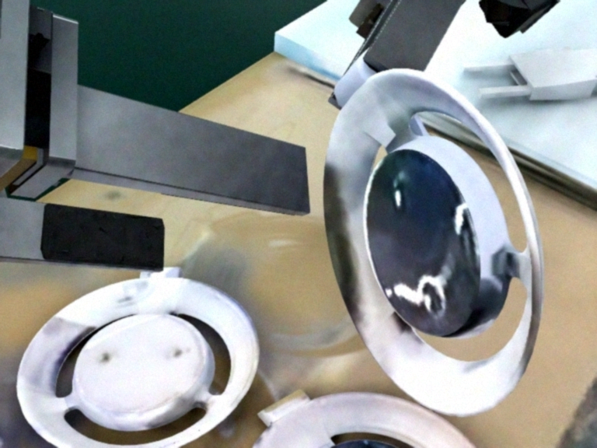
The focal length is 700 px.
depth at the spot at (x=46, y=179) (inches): 6.4
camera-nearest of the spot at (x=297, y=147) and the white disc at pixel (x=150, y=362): spot at (x=297, y=147)
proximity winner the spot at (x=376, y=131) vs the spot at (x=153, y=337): spot at (x=376, y=131)
